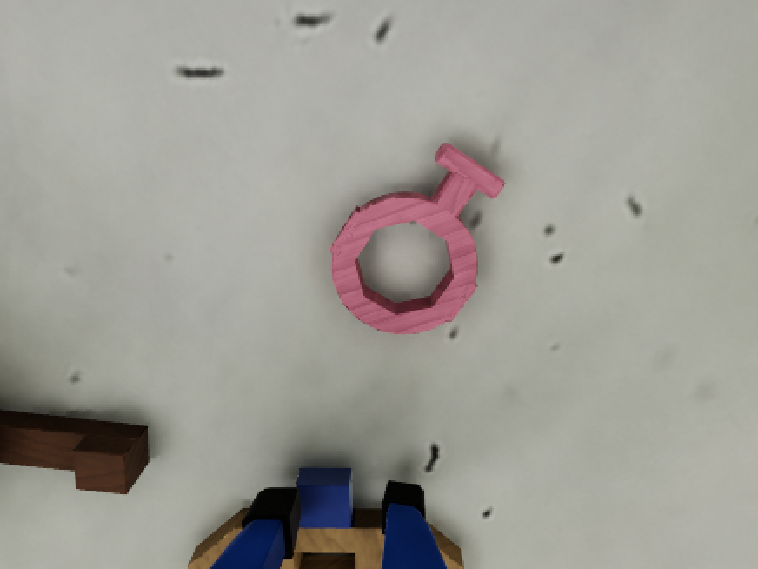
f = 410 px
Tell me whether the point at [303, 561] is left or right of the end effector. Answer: Left
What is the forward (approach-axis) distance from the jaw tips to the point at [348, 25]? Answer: 1.1 centimeters
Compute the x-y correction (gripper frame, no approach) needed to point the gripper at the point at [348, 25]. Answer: Right by 0.4 centimeters; up by 12.7 centimeters
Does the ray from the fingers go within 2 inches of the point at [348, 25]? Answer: No
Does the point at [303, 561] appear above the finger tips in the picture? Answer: No
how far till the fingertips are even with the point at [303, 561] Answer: 0.5 centimeters
